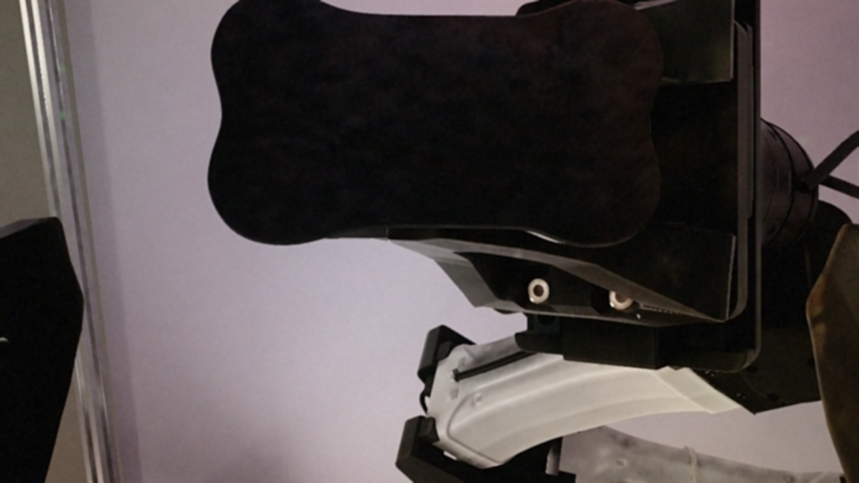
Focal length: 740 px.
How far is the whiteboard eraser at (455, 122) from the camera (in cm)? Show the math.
Physical size: about 6.7 cm
Edge pixels: (220, 121), (649, 123)
Apparent size = sqrt((649 - 220)^2 + (123 - 121)^2) = 429 px
Distance = focal length * physical size / apparent size = 740 * 6.7 / 429 = 11.6 cm
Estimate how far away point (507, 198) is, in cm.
11.7
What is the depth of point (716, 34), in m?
0.16
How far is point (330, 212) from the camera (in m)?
0.12
